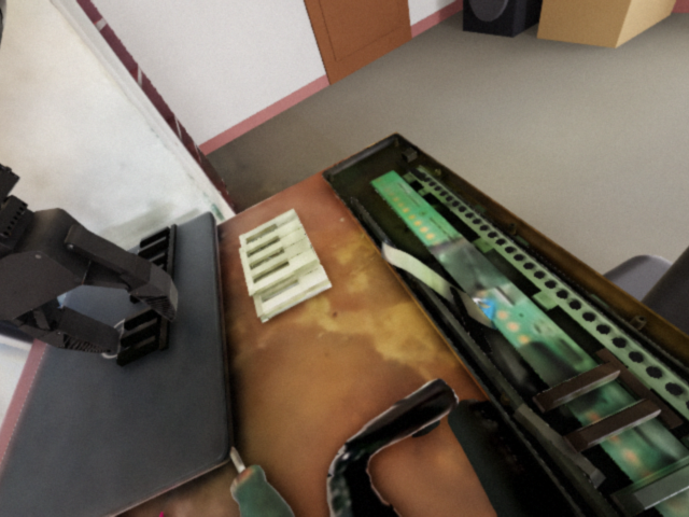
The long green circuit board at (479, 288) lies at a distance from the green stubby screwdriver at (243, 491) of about 24cm.
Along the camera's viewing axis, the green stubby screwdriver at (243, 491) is 21cm out.
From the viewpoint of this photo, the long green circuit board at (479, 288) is 26cm away.
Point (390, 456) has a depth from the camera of 22cm.
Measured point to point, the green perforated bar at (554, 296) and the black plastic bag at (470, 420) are 12cm apart.
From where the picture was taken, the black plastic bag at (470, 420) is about 22cm away.
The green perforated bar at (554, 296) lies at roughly 25cm from the camera.
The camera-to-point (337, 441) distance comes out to 24cm.
